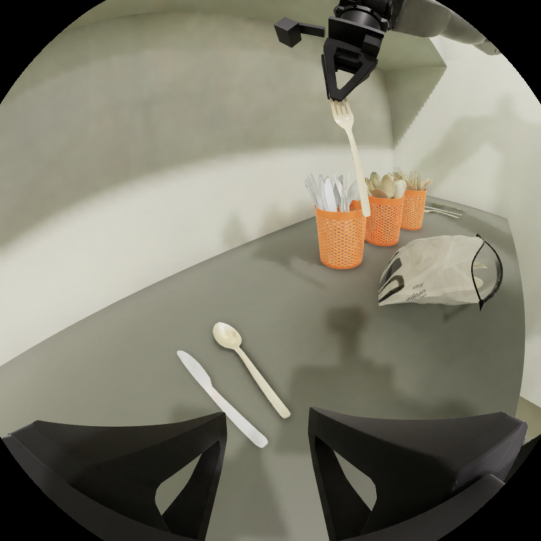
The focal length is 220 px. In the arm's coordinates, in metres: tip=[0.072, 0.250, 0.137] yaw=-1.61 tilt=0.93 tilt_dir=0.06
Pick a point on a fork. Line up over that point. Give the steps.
Fork: at (346, 122)
Going straight down, the gripper lands at: (287, 462)
Gap right in the picture ≈ 0.113 m
Gap up in the picture ≈ 0.235 m
Picture right, in the arm's axes = (cos(yaw), sin(yaw)) = (cos(-1.61), sin(-1.61)) = (-0.039, -0.999)
Picture up, in the arm's axes = (-sin(yaw), cos(yaw)) = (0.999, -0.039)
Move = gap right * picture right + gap up * picture up = 0.113 * (-0.039, -0.999) + 0.235 * (0.999, -0.039) = (0.230, -0.122) m
New position = tip + move = (0.072, 0.250) + (0.230, -0.122) = (0.302, 0.128) m
Length of the move = sqrt(0.230^2 + (-0.122)^2) = 0.260 m
Lined up before moving (within 0.02 m)? 0.260 >= 0.02, so no
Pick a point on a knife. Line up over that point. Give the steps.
Knife: at (246, 425)
Going straight down, the gripper lands at: (287, 462)
Gap right in the picture ≈ -0.036 m
Gap up in the picture ≈ 0.038 m
Picture right, in the arm's axes = (cos(yaw), sin(yaw)) = (cos(-1.61), sin(-1.61)) = (-0.039, -0.999)
Picture up, in the arm's axes = (-sin(yaw), cos(yaw)) = (0.999, -0.039)
Move = gap right * picture right + gap up * picture up = -0.036 * (-0.039, -0.999) + 0.038 * (0.999, -0.039) = (0.039, 0.034) m
New position = tip + move = (0.072, 0.250) + (0.039, 0.034) = (0.111, 0.284) m
Length of the move = sqrt(0.039^2 + 0.034^2) = 0.052 m
Lined up before moving (within 0.02 m)? 0.052 >= 0.02, so no
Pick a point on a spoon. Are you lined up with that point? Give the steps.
Spoon: at (224, 330)
Going straight down, the gripper lands at: (287, 462)
Gap right in the picture ≈ -0.075 m
Gap up in the picture ≈ 0.169 m
Picture right, in the arm's axes = (cos(yaw), sin(yaw)) = (cos(-1.61), sin(-1.61)) = (-0.039, -0.999)
Picture up, in the arm's axes = (-sin(yaw), cos(yaw)) = (0.999, -0.039)
Move = gap right * picture right + gap up * picture up = -0.075 * (-0.039, -0.999) + 0.169 * (0.999, -0.039) = (0.172, 0.068) m
New position = tip + move = (0.072, 0.250) + (0.172, 0.068) = (0.244, 0.318) m
Length of the move = sqrt(0.172^2 + 0.068^2) = 0.185 m
Lined up (within 0.02 m)? 0.185 >= 0.02, so no
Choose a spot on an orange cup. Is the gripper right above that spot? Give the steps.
Orange cup: at (343, 215)
Going straight down, the gripper lands at: (287, 462)
Gap right in the picture ≈ 0.116 m
Gap up in the picture ≈ 0.284 m
Picture right, in the arm's axes = (cos(yaw), sin(yaw)) = (cos(-1.61), sin(-1.61)) = (-0.039, -0.999)
Picture up, in the arm's axes = (-sin(yaw), cos(yaw)) = (0.999, -0.039)
Move = gap right * picture right + gap up * picture up = 0.116 * (-0.039, -0.999) + 0.284 * (0.999, -0.039) = (0.279, -0.127) m
New position = tip + move = (0.072, 0.250) + (0.279, -0.127) = (0.351, 0.123) m
Length of the move = sqrt(0.279^2 + (-0.127)^2) = 0.307 m
Lined up (within 0.02 m)? 0.307 >= 0.02, so no
